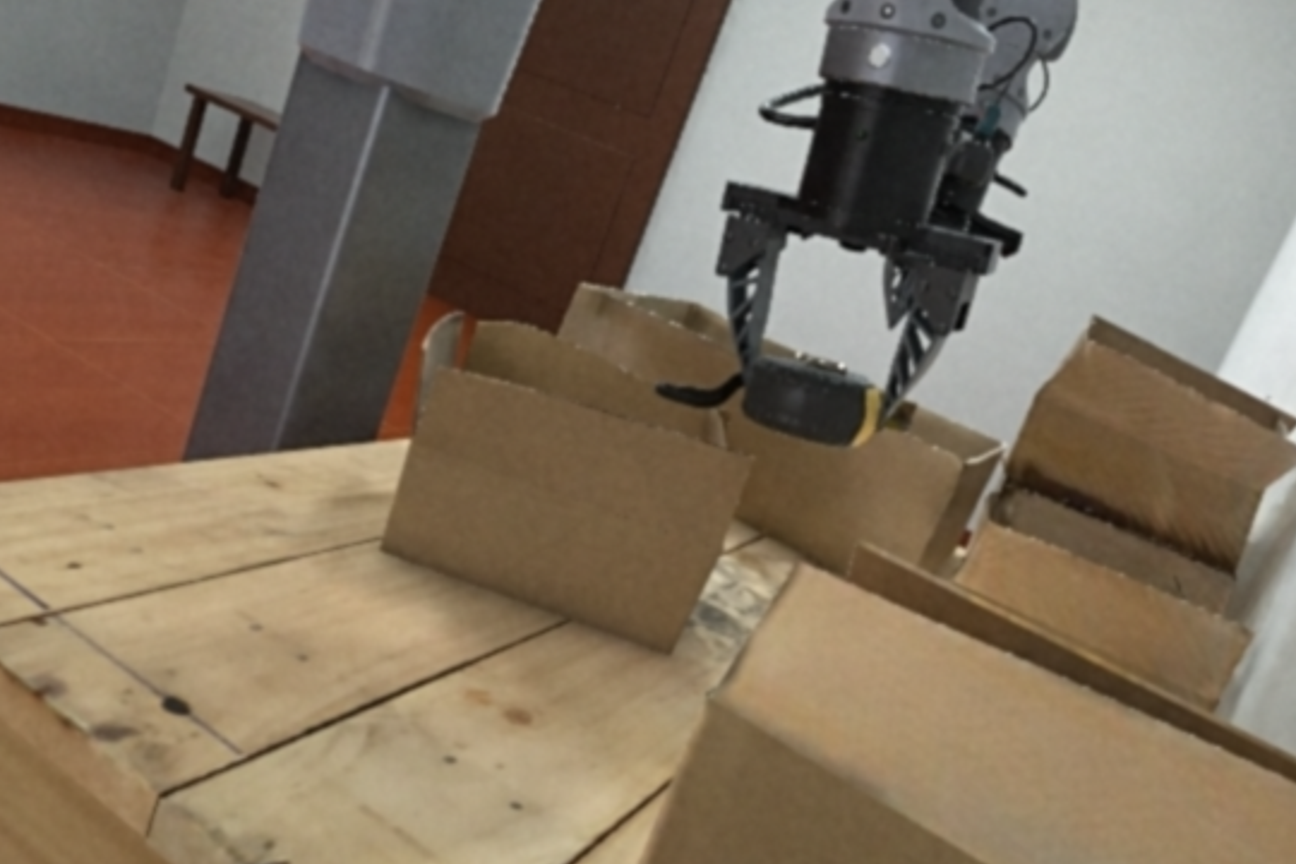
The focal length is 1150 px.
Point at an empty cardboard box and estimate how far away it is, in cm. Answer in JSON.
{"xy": [1136, 450], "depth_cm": 81.3}
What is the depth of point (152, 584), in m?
0.507
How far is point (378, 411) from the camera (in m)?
0.960
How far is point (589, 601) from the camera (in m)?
0.630
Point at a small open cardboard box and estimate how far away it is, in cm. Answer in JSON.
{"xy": [490, 488], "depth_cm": 61.8}
